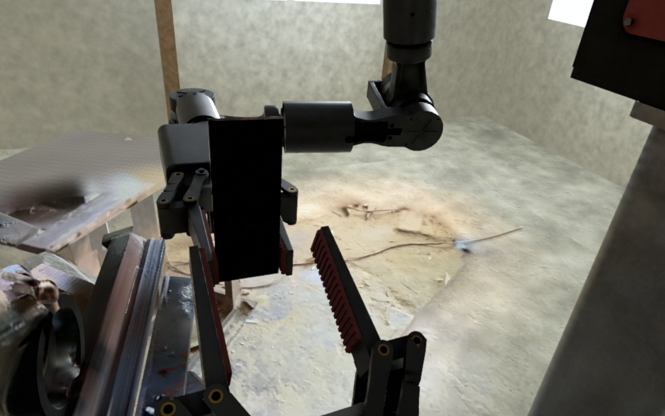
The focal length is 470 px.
From where the picture was taken, point [79, 349] is about 41cm away.
Relative to the camera, the thick black ring @ [22, 389] sits at a depth of 33cm.
Between the black rectangular block @ [240, 150] and point [630, 260], the one that lies farther from the camera is point [630, 260].
